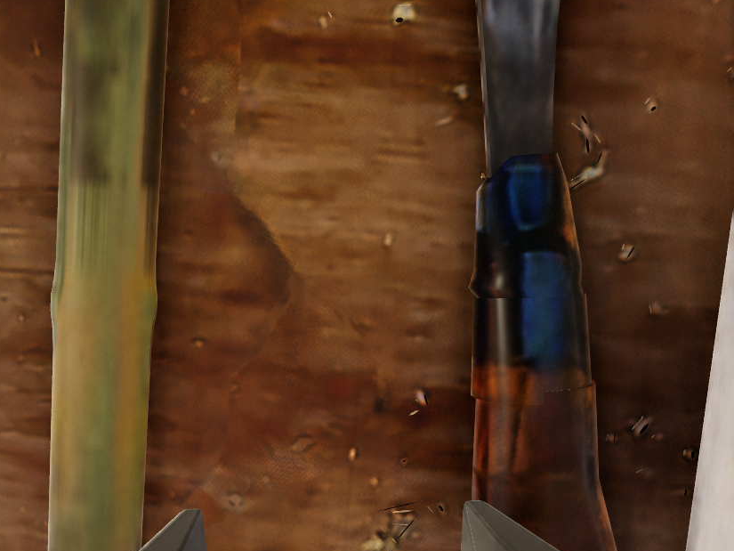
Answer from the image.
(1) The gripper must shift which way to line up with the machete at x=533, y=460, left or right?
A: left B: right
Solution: B
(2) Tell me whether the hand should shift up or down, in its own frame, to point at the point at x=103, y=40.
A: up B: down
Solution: A
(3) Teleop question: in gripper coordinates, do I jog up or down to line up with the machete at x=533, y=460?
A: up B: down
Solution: B
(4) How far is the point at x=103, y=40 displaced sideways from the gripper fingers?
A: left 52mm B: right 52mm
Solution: A
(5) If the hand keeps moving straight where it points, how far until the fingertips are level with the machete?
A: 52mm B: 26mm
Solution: A
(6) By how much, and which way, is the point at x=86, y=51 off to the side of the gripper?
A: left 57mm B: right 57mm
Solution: A
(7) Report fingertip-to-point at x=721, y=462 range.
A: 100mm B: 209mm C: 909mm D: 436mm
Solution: A
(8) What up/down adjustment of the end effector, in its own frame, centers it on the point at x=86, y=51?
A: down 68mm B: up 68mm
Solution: B
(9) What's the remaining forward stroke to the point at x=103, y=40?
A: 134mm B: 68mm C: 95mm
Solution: C
